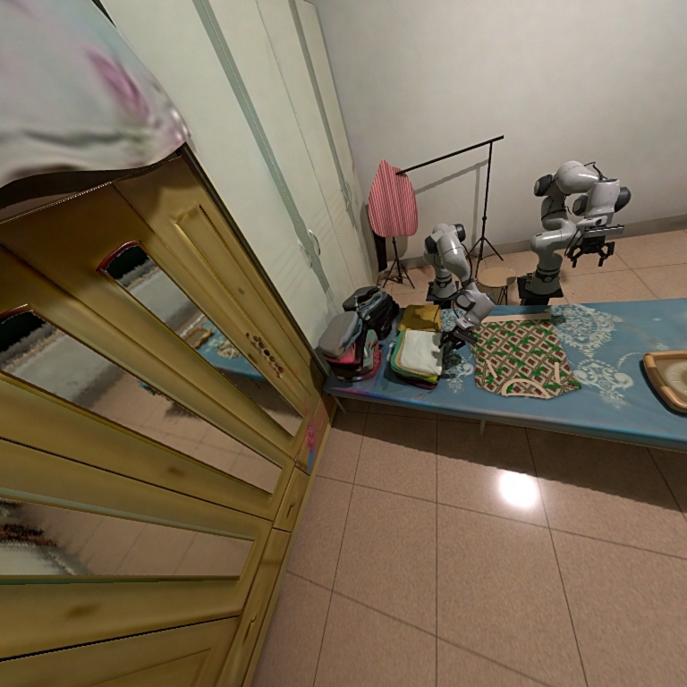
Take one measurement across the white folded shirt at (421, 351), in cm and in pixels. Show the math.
Physical span ≈ 22.8 cm
Edge pixels: (402, 350), (442, 354)
Apparent span = √((442 - 402)² + (354 - 350)²) = 40 px
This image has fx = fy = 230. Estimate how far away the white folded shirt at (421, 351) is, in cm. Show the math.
Distance = focal length · physical span / apparent span = 230 · 22.8 / 40 = 131.1 cm
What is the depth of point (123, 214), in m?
0.670
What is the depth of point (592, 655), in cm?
88.8
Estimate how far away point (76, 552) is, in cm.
58.2
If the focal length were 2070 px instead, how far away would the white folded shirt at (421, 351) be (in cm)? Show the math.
Distance = focal length · physical span / apparent span = 2070 · 22.8 / 40 = 1179.9 cm
